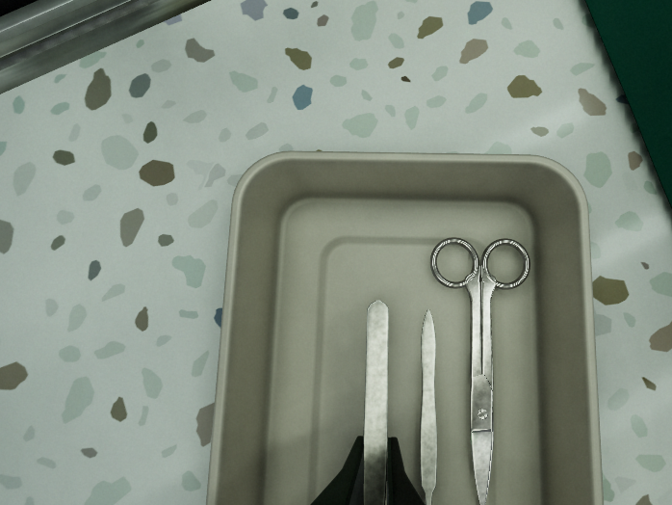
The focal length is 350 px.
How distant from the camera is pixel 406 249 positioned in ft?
0.62

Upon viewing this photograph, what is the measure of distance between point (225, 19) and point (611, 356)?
0.996 feet

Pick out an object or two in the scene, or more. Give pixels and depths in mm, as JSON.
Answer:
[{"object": "silver instrument", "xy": [379, 343], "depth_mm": 148}, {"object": "silver scissors", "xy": [481, 323], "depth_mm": 172}]

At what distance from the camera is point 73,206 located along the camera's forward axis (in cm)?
23.5

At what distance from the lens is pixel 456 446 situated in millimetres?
169

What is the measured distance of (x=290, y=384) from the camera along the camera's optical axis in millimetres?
192

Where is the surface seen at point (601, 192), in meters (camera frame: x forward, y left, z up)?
(0.176, -0.154, 0.035)

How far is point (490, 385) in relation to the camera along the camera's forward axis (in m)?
0.17

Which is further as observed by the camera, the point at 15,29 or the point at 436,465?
the point at 15,29

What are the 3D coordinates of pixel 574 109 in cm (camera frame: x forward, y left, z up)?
(18.6, -14.4, 8.5)

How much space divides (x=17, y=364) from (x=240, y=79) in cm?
20.4

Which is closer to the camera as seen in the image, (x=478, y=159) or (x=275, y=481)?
(x=478, y=159)

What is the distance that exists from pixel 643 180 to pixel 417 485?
21.0cm

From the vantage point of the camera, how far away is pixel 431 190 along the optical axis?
0.18 metres

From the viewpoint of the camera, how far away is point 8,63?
272 mm

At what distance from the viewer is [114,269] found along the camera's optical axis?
22.3 centimetres

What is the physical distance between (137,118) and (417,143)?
170mm

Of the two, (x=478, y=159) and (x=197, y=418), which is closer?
(x=478, y=159)
